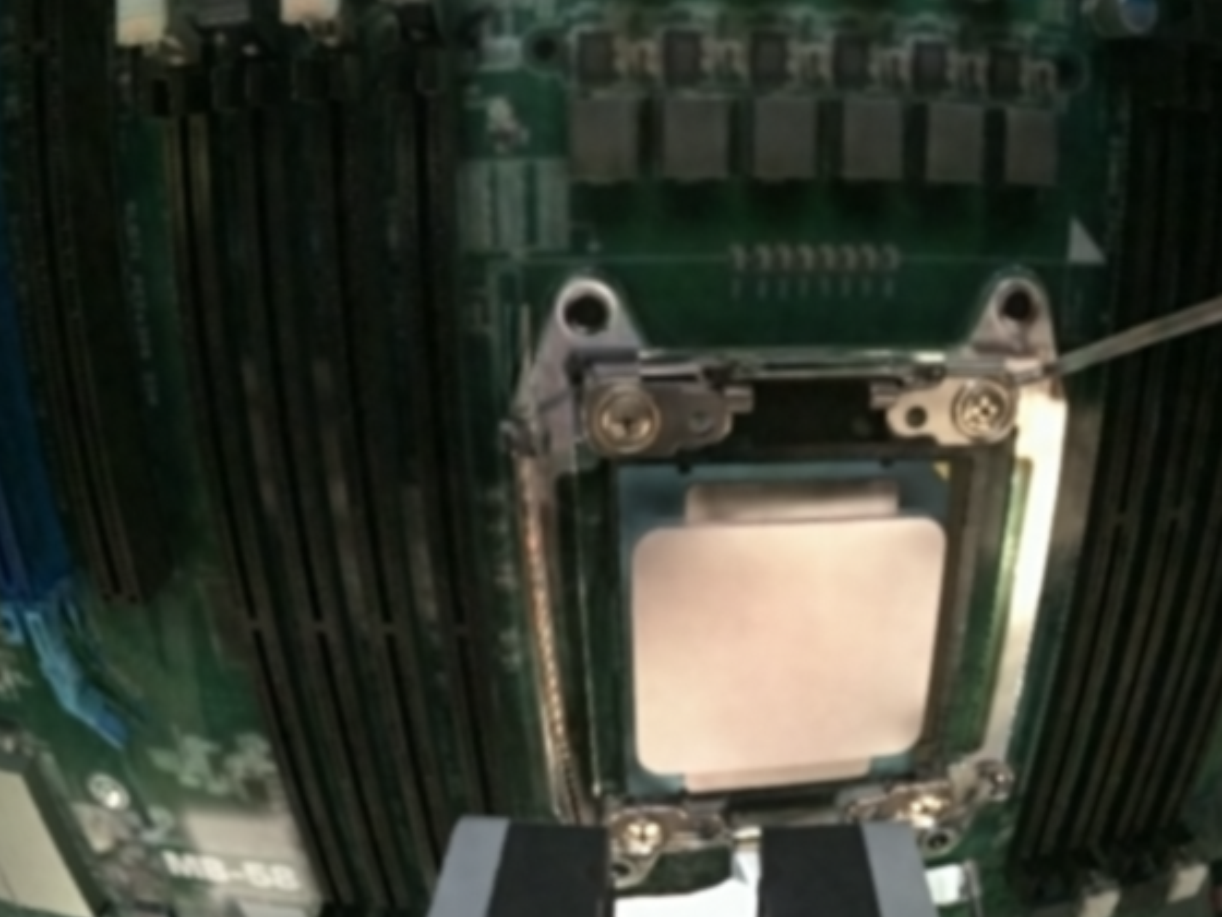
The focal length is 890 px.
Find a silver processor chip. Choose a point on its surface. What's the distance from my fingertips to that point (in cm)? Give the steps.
Where the fingertips would meet: at (685, 857), depth ≈ 8.3 cm
Silver processor chip: at (780, 581), depth ≈ 11.5 cm
Forward = object depth − fingertip depth = 11.5 − 8.3 = 3.2 cm
Right of the fingertips ≈ 1.2 cm
Down from the fingertips ≈ -2.3 cm
Distance = √(forward² + right² + down²) = √(3.2² + 1.2² + (-2.3)²) = 4.1 cm
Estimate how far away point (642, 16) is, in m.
0.100
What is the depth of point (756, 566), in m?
0.113
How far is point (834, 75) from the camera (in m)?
0.103
